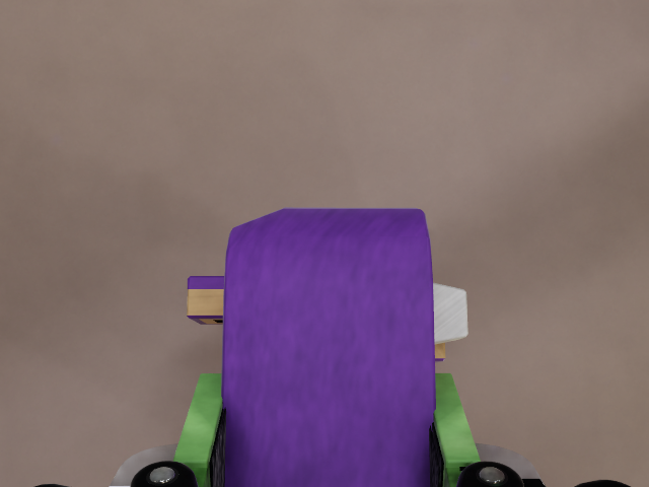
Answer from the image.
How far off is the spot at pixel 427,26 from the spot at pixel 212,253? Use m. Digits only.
0.191
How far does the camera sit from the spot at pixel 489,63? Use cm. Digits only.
47.5
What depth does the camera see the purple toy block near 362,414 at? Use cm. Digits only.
16.6
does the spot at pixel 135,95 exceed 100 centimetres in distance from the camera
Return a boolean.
false
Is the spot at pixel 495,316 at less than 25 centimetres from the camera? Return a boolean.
false
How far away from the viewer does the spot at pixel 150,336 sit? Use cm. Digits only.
44.3
